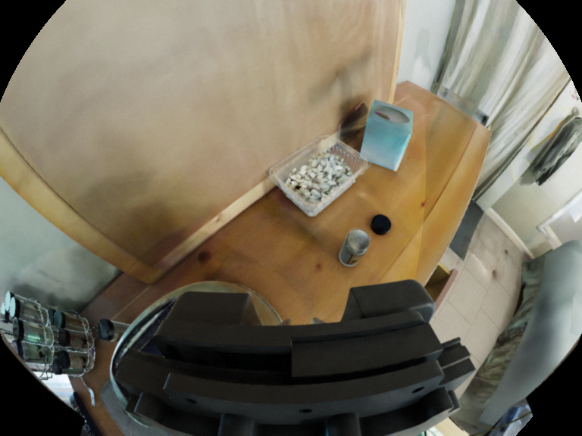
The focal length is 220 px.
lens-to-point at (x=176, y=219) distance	35 centimetres
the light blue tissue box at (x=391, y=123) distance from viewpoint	42 centimetres
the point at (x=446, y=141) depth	58 centimetres
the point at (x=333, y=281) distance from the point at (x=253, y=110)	34 centimetres
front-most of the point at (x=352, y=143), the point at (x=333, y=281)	The point at (x=333, y=281)
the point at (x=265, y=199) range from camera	49 centimetres
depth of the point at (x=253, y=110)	33 centimetres
